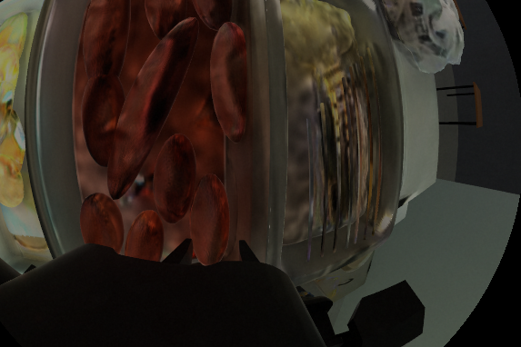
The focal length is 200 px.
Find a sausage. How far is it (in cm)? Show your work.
Location: (205, 224)
Endpoints: (189, 219), (230, 219)
Apparent size = 230 - 189 = 41 px
Physical size: about 3.0 cm
Depth = focal length * physical size / apparent size = 200 * 3.0 / 41 = 14.6 cm
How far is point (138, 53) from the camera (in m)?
0.136
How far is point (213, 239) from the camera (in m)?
0.139
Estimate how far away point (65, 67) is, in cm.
11.4
